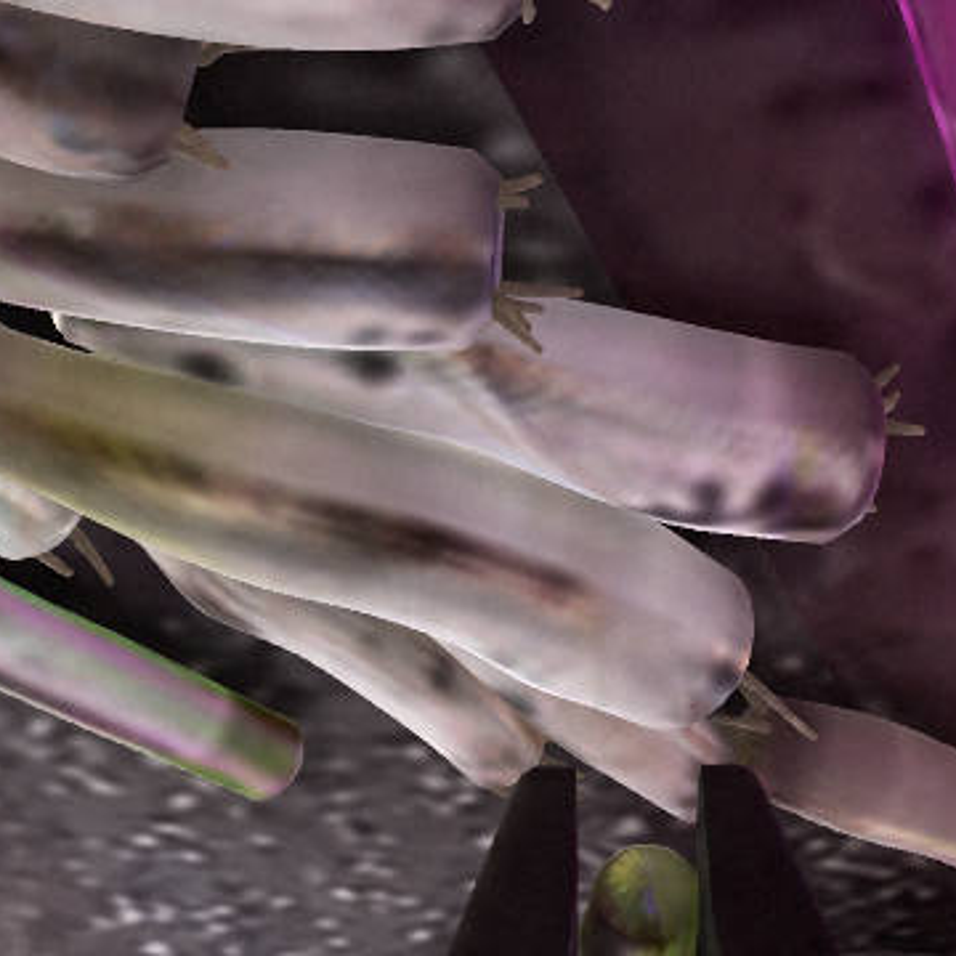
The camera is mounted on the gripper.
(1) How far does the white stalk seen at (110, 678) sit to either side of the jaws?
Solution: 4.1 cm to the left
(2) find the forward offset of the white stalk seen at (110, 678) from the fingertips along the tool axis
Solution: 2.6 cm
